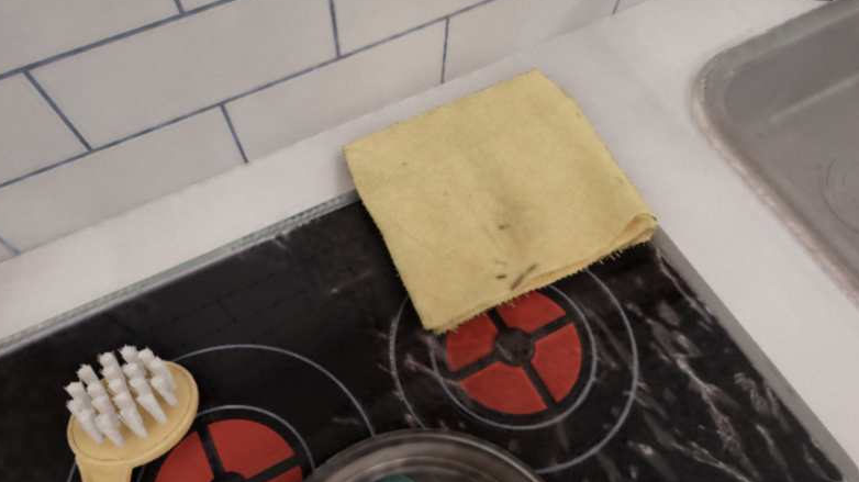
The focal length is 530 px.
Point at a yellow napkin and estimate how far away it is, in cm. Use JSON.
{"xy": [457, 170], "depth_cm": 21.8}
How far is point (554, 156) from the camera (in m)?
0.22
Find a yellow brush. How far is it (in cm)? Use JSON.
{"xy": [130, 422], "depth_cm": 15.8}
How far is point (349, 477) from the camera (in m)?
0.17
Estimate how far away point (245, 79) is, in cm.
19.8
